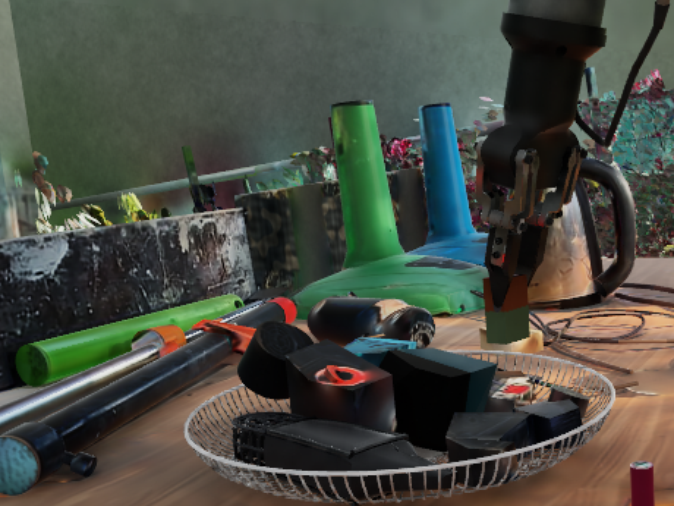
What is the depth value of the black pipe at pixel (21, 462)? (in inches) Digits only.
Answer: 28.4
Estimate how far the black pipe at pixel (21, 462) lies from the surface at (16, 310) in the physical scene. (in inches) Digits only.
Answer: 18.1
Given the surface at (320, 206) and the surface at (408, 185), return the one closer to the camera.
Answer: surface at (320, 206)
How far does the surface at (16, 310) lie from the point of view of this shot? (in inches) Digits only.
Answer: 45.2
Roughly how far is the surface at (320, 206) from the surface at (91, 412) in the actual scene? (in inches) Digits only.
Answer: 38.6
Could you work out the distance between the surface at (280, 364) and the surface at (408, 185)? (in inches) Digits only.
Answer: 52.1
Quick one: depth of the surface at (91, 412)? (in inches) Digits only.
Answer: 32.0
